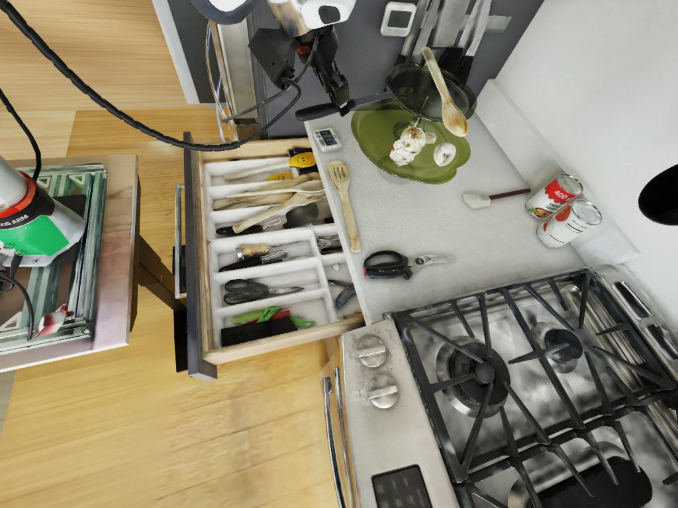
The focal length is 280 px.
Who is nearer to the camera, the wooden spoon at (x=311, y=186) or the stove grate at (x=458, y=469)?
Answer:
The stove grate
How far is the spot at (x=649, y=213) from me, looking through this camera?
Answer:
~38.1 cm
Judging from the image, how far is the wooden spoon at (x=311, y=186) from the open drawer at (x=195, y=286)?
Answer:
~42.2 cm
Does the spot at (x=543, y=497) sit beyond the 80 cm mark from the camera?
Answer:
No
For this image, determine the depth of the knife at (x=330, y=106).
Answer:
~58.2 cm
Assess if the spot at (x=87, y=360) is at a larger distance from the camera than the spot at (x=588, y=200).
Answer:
Yes
